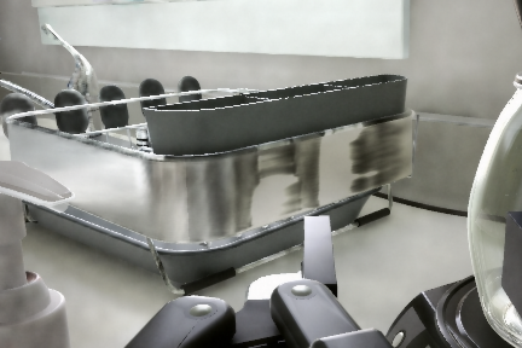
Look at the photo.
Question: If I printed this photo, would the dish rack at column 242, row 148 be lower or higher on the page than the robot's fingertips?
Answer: Higher

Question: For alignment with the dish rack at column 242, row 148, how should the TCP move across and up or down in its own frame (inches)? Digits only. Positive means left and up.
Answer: 3.0, -2.4

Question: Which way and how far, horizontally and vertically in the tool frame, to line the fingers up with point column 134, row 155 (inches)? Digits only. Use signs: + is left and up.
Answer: 6.2, -2.6

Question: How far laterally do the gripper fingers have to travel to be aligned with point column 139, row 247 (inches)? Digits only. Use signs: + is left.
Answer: 6.4

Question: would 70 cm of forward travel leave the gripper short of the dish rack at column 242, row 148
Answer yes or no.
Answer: No

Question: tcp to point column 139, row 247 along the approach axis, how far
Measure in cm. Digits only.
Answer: 32.0

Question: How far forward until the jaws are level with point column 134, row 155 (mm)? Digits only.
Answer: 310

